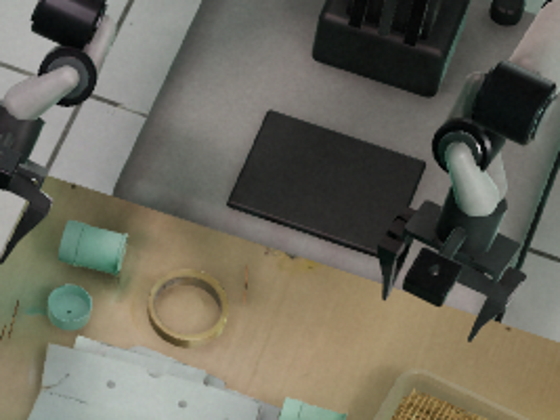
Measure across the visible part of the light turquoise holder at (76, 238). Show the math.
Actual size ≈ 7.1 cm
Edges: (60, 239), (123, 255)
Size in the image = sqrt((123 - 60)^2 + (255 - 239)^2) = 65 px
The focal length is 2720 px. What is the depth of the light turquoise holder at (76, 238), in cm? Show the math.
Distance = focal length * actual size / size in the image = 2720 * 7.1 / 65 = 297.1 cm
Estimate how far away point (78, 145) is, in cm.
347.3
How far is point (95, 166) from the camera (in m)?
3.458
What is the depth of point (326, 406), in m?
2.958
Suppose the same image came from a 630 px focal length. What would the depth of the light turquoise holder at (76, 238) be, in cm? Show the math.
Distance = focal length * actual size / size in the image = 630 * 7.1 / 65 = 68.8 cm
